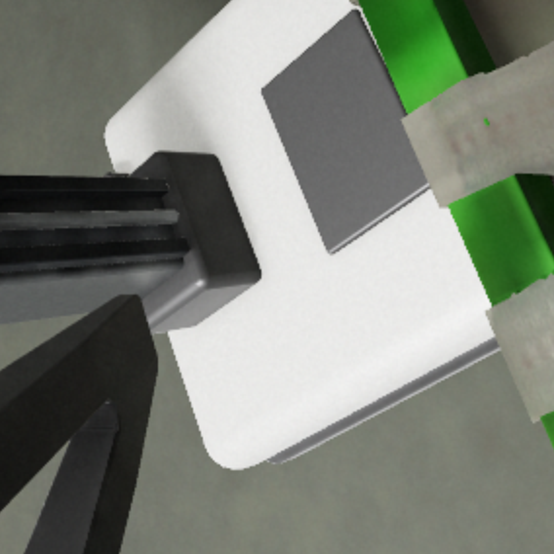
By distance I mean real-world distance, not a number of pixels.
Between the spot at pixel column 178, row 439 and the spot at pixel column 322, row 215, the distance is 603 mm.
The estimated depth of the spot at pixel column 160, row 303 from the camera is 863 mm.
The picture puts the spot at pixel column 178, row 439 at a depth of 1300 mm.
Seen from the camera, the spot at pixel column 229, row 357 lies at a depth of 924 mm.
The z-distance from the camera to the spot at pixel column 32, row 6 is 1523 mm.
